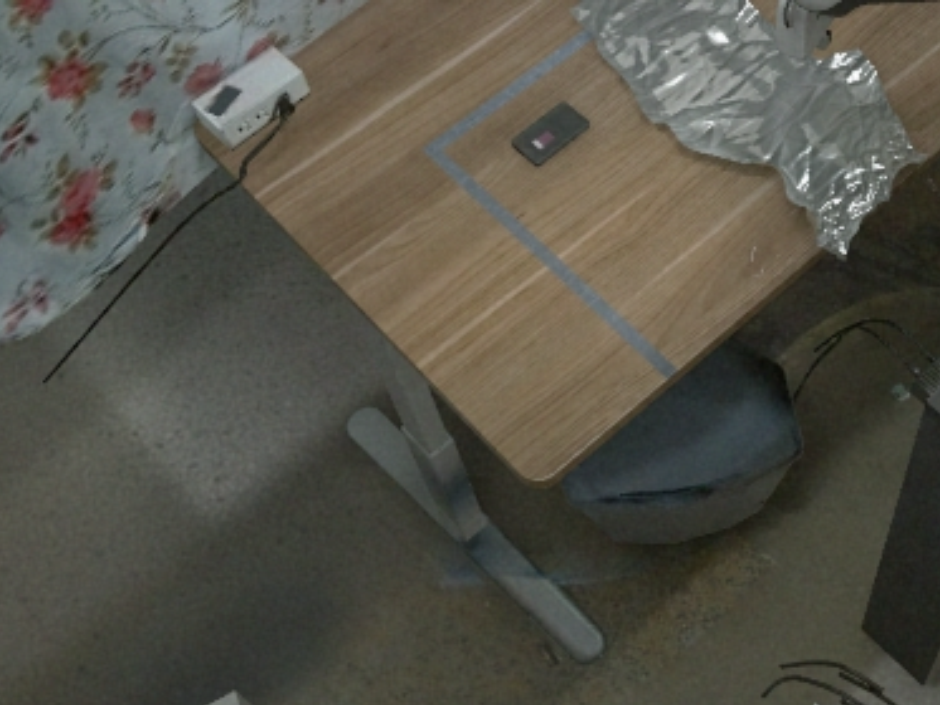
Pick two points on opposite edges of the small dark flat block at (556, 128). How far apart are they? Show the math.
Real size ≈ 10.0 cm
Opposite edges: (522, 155), (579, 111)
Size in the image = √((579 - 522)² + (155 - 111)²) = 72 px
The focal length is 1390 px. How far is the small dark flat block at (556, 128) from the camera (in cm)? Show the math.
Distance from the camera = focal length · real size / size in the image = 1390 · 10.0 / 72 = 193.1 cm
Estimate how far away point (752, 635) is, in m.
2.396
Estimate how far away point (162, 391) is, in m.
2.714
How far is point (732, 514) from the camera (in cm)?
239.4
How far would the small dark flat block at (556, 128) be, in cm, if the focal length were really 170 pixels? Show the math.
Distance from the camera = focal length · real size / size in the image = 170 · 10.0 / 72 = 23.6 cm
